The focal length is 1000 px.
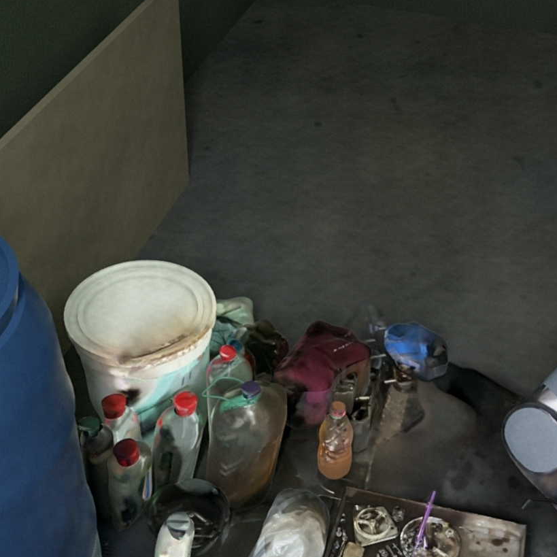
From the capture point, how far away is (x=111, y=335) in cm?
193.2

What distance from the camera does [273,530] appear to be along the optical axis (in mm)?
1821

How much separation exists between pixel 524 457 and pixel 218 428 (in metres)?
0.641

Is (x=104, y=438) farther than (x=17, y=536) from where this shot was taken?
Yes

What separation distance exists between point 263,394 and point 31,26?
1064 mm

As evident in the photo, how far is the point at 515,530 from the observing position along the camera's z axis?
1.929 m

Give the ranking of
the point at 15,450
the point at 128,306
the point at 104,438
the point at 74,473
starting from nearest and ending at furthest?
the point at 15,450
the point at 74,473
the point at 104,438
the point at 128,306

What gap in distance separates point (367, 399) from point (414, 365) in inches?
7.47

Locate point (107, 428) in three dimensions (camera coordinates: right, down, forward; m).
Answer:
(-0.320, 0.281, 1.866)

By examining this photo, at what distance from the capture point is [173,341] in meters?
1.908

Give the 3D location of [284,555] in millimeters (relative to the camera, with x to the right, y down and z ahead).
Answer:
(11, 489, 1774)

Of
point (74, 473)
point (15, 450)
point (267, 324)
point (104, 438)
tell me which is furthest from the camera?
point (267, 324)

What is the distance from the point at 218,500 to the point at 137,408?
0.801 ft

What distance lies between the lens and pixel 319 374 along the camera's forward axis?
201.3 cm

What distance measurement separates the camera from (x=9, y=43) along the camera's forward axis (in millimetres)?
2231

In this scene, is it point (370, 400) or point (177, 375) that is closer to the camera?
point (177, 375)

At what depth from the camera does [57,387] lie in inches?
56.90

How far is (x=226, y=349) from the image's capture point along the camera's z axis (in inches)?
76.13

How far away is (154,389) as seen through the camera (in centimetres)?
194.1

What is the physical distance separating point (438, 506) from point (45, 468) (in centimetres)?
83.6

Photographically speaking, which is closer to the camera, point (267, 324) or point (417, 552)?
point (417, 552)

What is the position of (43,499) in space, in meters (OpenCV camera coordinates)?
(-0.344, 0.324, 1.465)

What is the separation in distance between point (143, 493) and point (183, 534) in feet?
0.725
